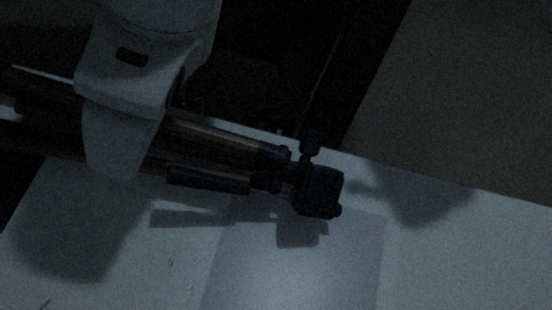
1. Range to the tripod @ [323, 190] in m?
About 0.456m from the camera.
2. Range to pixel [279, 247] in m?
About 0.490m from the camera.
3. Range to pixel [476, 32] in m?
About 2.002m from the camera.
4. Range to pixel [170, 101] in m?
About 0.336m from the camera.
5. Range to pixel [323, 28] in m?
About 0.964m from the camera.
6. Range to pixel [44, 200] in m?
About 0.475m from the camera.
7. Which is the more distant of pixel [366, 77] and pixel [551, 190]?
Pixel [551, 190] is the farther one.
8. Please determine how far apart pixel [476, 32] and the tripod @ [323, 190] are. Give it in m.
About 1.842m apart.
